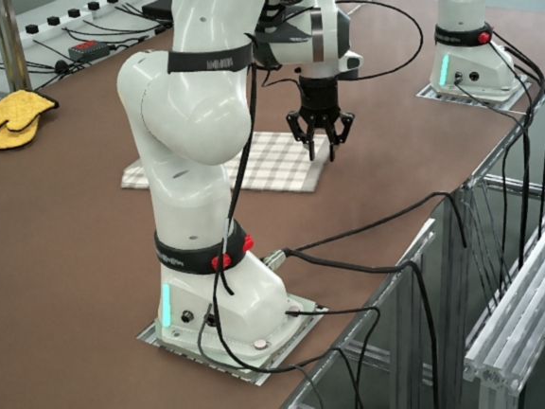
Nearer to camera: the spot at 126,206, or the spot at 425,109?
the spot at 126,206

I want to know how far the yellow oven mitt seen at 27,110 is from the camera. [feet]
6.3 ft

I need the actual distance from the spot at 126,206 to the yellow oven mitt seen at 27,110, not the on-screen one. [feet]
1.7 ft

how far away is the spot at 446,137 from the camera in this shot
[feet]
5.7 ft

